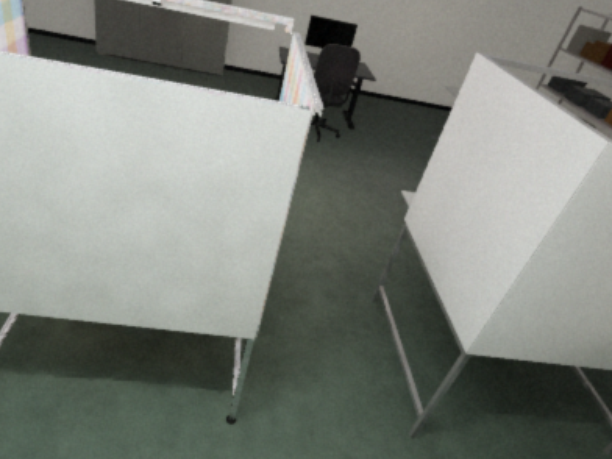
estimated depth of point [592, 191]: 164 centimetres
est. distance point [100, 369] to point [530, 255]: 214 centimetres
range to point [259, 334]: 284 centimetres
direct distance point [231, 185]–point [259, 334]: 157 centimetres
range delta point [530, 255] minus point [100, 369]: -56 centimetres
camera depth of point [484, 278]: 205 centimetres
